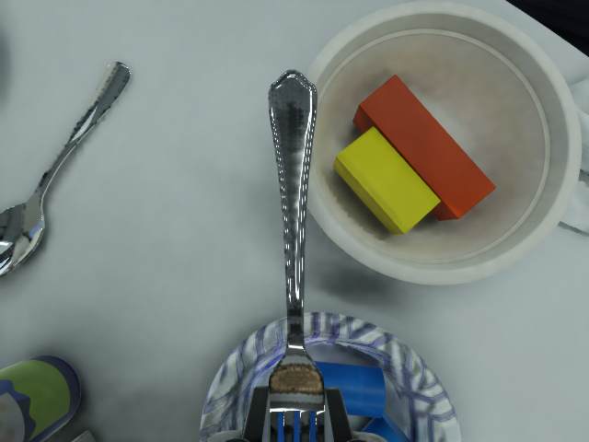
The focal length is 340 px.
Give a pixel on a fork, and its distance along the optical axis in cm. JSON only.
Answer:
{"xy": [298, 120], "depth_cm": 15.0}

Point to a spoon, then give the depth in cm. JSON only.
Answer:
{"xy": [21, 229], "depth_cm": 23.3}

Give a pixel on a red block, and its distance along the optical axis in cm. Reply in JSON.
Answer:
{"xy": [411, 131], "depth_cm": 19.9}

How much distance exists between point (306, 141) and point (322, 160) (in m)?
0.068

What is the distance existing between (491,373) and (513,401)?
0.076 ft

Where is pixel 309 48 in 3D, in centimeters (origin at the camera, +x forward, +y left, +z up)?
(24.6, -1.1, 12.6)

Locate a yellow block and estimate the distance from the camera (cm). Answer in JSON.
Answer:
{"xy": [385, 175], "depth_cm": 19.7}

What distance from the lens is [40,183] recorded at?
0.229 metres

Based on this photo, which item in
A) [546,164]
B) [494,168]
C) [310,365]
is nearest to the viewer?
[310,365]

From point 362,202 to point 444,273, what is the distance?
0.078 metres

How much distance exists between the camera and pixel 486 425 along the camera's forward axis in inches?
8.86

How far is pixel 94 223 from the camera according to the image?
23.6cm

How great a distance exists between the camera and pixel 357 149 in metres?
0.198

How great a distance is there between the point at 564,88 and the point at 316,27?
0.531 feet

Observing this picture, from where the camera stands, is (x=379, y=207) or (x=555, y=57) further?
(x=555, y=57)

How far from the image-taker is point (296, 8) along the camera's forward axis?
248 millimetres

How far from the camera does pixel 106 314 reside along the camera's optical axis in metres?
0.231

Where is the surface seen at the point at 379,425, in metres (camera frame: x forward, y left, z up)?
(0.201, -0.051, -0.122)

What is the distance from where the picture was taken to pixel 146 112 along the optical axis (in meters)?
0.242

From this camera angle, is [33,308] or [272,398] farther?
[33,308]

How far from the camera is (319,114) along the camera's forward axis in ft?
0.643
